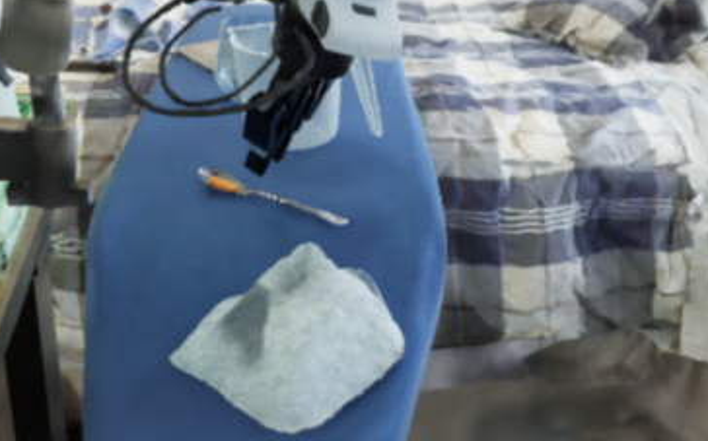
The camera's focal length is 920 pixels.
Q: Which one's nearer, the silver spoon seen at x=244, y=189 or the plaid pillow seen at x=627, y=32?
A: the silver spoon
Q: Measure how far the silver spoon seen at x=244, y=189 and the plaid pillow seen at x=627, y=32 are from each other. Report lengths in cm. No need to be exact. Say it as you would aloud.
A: one hundred thirty-three centimetres
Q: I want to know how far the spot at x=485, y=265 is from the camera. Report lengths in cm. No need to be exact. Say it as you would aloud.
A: one hundred fifty-nine centimetres
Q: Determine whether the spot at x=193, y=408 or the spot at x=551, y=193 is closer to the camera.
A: the spot at x=193, y=408
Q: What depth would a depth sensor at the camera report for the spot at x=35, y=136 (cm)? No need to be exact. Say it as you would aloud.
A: forty centimetres
